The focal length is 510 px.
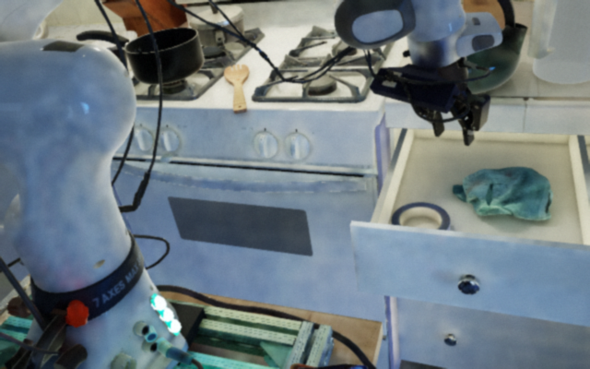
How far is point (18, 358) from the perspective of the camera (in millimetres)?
525

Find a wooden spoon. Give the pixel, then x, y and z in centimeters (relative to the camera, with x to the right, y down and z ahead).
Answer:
(241,107), at (-11.6, -16.8, 111.3)

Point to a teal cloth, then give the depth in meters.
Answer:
(525, 194), 0.951 meters

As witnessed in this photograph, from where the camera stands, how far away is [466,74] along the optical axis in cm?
78.1

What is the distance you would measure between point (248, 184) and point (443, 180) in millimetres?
427

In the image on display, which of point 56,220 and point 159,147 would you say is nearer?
point 56,220

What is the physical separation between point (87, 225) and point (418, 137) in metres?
0.901

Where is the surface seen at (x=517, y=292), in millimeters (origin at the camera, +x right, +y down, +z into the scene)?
(343, 167, 785)

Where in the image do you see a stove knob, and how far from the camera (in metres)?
(139,139), 1.224 metres

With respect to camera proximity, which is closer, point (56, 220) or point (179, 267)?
point (56, 220)

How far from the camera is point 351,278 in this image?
127.9cm

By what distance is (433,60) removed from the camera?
73.9 cm

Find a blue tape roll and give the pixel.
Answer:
(428, 213)

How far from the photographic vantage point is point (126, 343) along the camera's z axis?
1.871ft

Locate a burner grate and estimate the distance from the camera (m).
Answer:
(274, 78), 1.237 m

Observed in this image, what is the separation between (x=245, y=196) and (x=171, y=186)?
8.38 inches

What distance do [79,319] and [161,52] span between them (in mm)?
815

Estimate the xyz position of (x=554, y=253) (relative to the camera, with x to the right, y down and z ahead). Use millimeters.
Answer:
(366, 97, 720)

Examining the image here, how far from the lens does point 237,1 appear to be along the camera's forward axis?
62.93 inches

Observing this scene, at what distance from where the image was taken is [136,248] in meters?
0.597

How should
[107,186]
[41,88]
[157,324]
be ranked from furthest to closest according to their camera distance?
1. [157,324]
2. [107,186]
3. [41,88]

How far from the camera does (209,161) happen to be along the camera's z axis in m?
1.244
